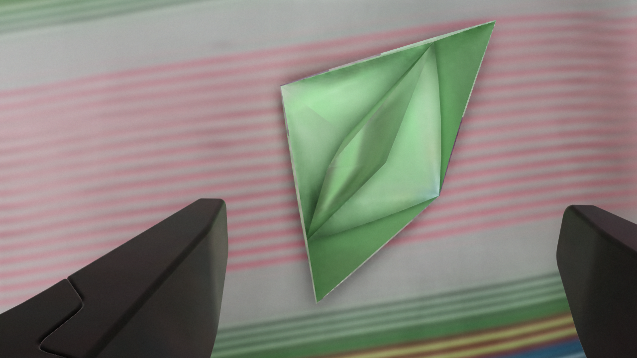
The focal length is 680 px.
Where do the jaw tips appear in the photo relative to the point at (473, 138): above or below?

below

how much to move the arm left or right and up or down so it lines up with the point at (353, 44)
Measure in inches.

left 0.2, up 0.5

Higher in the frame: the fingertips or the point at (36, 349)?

the fingertips

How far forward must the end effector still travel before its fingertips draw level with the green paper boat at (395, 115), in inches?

2.5

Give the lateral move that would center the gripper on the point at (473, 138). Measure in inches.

right 1.1

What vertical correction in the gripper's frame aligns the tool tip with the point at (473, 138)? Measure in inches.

down 0.4

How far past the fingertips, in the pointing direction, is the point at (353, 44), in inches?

2.9

